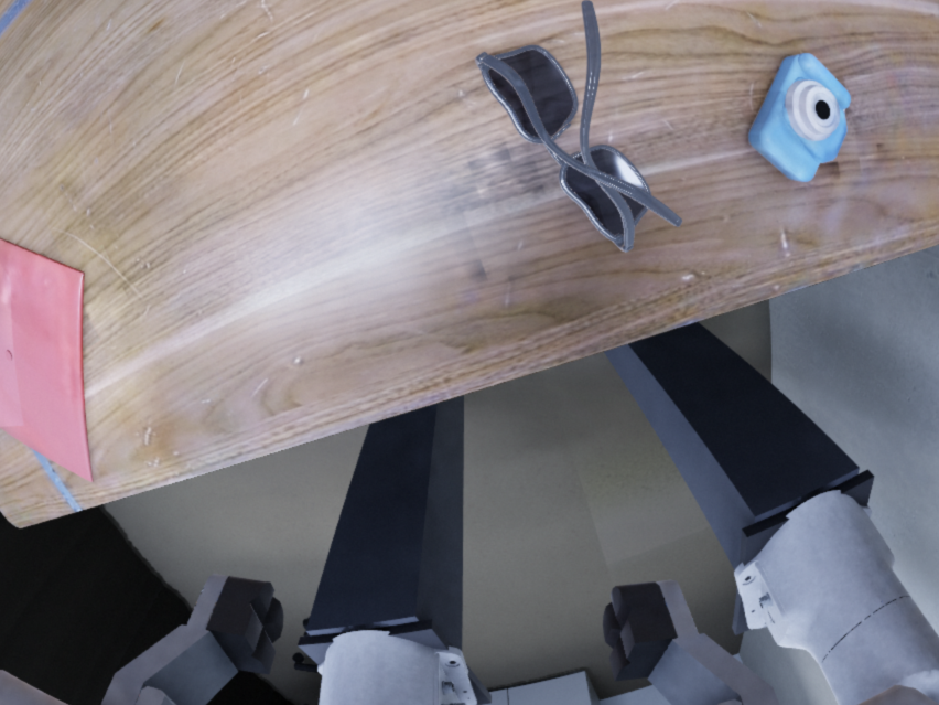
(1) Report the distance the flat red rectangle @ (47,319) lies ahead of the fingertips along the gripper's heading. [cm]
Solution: 21.8cm
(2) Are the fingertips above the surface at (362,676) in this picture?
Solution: yes
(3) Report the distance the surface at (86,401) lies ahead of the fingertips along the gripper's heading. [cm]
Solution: 22.2cm
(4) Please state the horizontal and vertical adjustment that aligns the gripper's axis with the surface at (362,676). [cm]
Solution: left 9.7cm; down 36.2cm
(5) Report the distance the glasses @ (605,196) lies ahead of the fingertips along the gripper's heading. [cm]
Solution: 22.1cm
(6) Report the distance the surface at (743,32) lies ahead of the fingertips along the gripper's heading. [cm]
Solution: 22.7cm
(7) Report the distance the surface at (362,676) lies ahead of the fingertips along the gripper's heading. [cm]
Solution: 15.3cm
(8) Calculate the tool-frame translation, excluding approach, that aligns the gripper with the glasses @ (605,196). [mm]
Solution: right 92mm; up 68mm
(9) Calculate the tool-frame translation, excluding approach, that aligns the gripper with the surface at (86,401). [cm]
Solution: left 33.9cm; down 7.9cm
